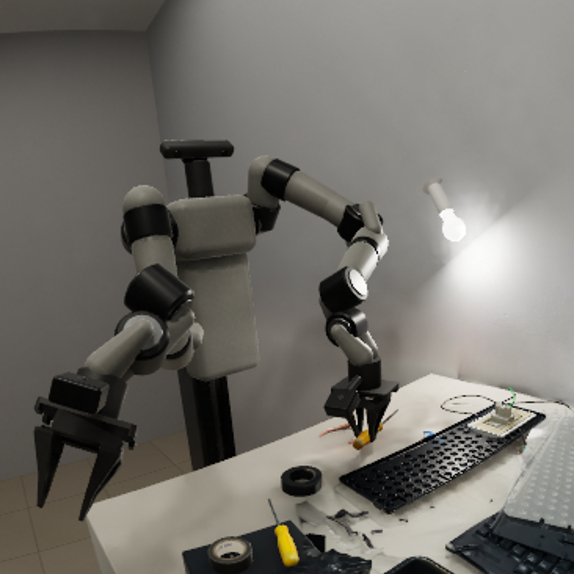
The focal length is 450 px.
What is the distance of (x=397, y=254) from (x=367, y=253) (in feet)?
1.45

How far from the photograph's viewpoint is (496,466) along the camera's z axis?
653 millimetres

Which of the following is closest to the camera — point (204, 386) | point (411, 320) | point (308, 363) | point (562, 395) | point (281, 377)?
point (562, 395)

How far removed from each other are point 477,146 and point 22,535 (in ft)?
7.16

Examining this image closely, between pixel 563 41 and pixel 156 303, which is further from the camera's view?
pixel 563 41

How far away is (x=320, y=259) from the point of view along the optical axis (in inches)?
59.31

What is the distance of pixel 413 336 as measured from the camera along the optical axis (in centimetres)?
121.1

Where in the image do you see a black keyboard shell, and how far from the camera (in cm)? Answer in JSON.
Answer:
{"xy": [454, 444], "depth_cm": 72.5}

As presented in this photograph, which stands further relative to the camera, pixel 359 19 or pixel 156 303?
pixel 359 19

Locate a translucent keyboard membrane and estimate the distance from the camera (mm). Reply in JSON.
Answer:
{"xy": [565, 477], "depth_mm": 547}

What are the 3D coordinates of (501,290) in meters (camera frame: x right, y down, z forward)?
(0.496, 0.000, 0.961)

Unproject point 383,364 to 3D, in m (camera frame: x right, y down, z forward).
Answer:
(0.295, 0.227, 1.323)

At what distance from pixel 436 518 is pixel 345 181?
1013mm

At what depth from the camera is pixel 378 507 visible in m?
0.58

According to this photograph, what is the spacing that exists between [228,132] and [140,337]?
63.73 inches

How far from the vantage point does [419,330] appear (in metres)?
1.19

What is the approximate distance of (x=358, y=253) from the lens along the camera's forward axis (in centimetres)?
79.7

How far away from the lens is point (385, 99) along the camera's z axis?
3.746 feet

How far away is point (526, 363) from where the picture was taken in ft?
3.02
